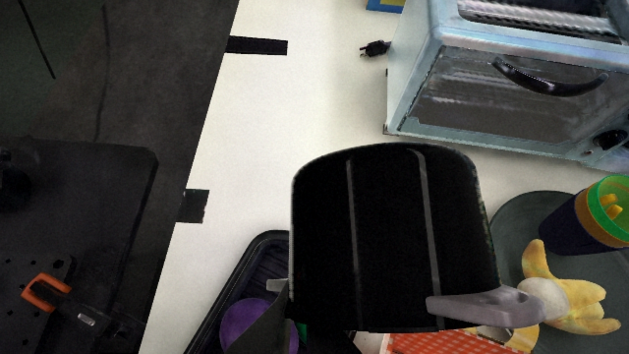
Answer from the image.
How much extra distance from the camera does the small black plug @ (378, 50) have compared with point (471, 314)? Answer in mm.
Roughly 476 mm.
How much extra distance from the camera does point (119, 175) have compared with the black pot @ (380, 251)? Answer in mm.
Roughly 291 mm.
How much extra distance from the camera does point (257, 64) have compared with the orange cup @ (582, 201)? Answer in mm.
Roughly 202 mm.
